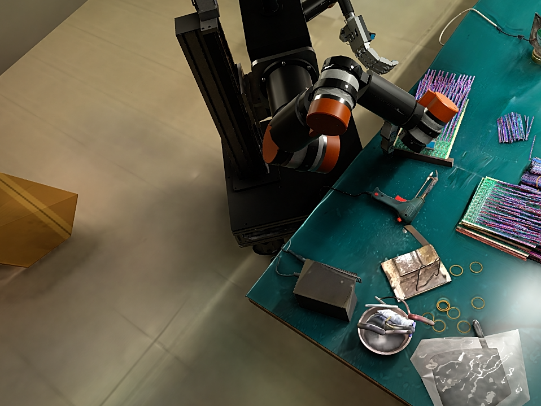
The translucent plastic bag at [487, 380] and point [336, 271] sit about 0.4 m from each other.
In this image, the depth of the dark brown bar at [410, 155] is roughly 1.7 m.
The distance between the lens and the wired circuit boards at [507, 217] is 1.5 m.
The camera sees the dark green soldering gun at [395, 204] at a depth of 1.6 m.
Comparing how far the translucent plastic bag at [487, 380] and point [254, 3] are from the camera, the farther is point [254, 3].
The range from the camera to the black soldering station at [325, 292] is 1.4 m.
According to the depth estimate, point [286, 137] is 1.3 m from the camera.
